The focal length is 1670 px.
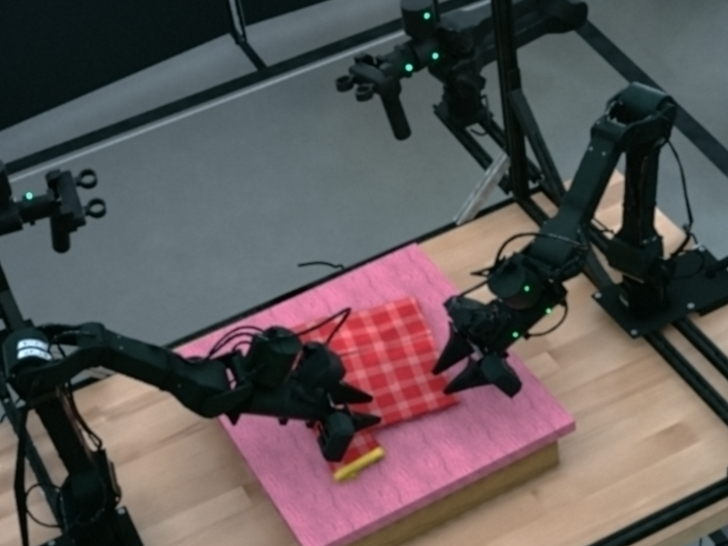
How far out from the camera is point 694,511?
7.581 feet

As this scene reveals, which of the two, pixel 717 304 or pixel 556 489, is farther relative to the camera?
pixel 717 304

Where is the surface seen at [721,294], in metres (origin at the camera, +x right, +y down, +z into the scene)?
(0.560, 0.034, 2.601)

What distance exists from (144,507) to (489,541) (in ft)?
1.71

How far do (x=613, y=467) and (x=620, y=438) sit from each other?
2.24 inches

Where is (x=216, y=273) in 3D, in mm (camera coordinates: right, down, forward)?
(-373, 0, 4227)

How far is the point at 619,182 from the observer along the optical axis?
2.88m

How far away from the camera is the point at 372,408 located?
2403mm

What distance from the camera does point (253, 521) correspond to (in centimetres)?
241.9

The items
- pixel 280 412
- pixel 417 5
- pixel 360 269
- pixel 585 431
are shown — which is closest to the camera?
pixel 280 412

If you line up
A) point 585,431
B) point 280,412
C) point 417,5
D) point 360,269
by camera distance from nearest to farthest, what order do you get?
point 280,412, point 585,431, point 360,269, point 417,5

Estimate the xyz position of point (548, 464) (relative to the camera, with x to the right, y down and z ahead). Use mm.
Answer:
(267, 277, 2404)

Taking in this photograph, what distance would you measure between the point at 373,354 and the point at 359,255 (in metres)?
1.74

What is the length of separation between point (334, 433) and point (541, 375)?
453 mm

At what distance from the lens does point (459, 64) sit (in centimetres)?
293.4

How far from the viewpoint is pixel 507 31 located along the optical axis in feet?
8.60

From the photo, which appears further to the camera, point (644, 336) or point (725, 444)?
point (644, 336)

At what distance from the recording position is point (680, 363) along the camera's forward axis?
2.51 metres

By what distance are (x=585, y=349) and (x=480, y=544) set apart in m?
0.41

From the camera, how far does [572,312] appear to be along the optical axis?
265.3cm

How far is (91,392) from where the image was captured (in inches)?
105.12

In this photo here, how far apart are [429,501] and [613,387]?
39.3 cm

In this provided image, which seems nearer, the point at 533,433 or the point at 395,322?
the point at 533,433
